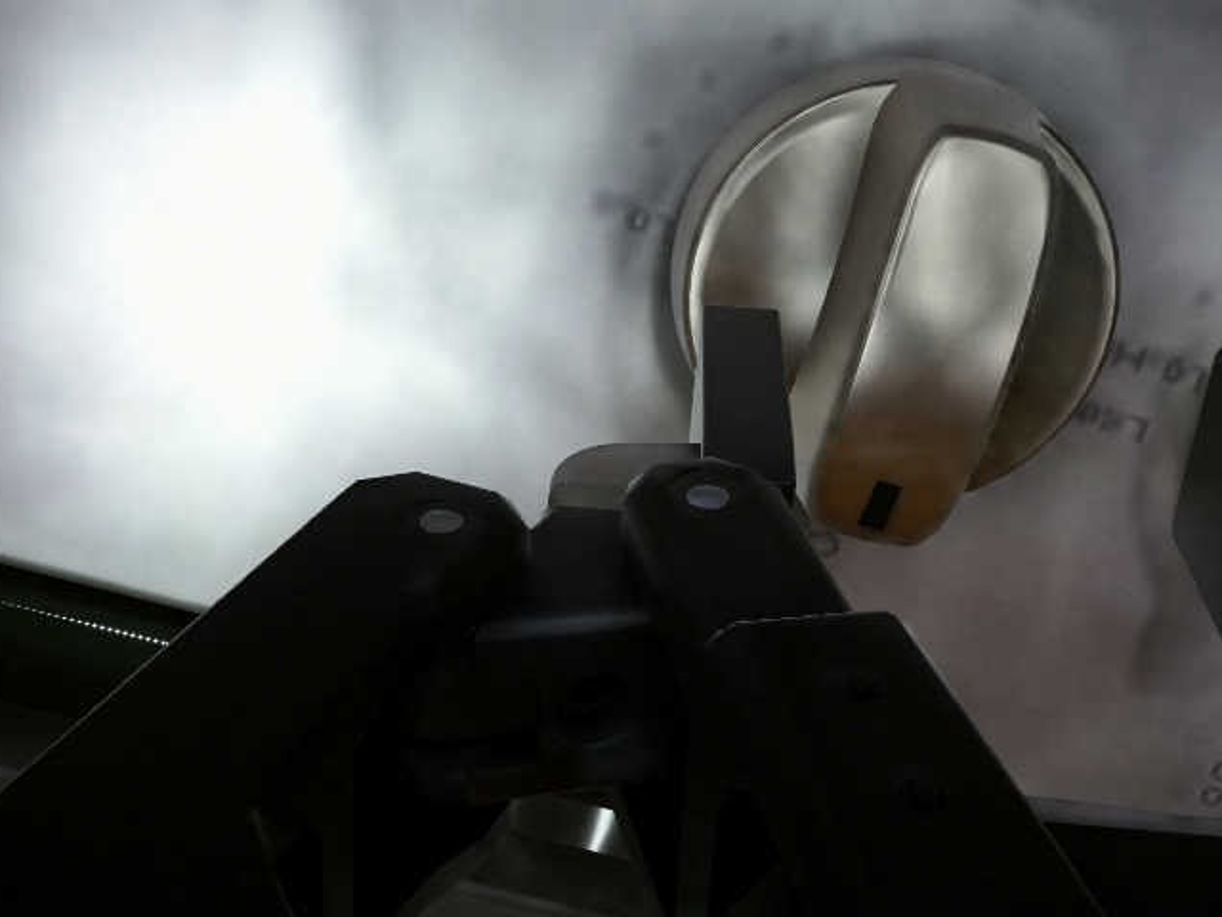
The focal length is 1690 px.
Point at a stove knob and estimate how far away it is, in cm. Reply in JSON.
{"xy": [961, 356], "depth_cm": 16.7}
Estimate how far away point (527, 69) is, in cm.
19.7
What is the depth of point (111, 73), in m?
0.20
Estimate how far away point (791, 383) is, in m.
0.19
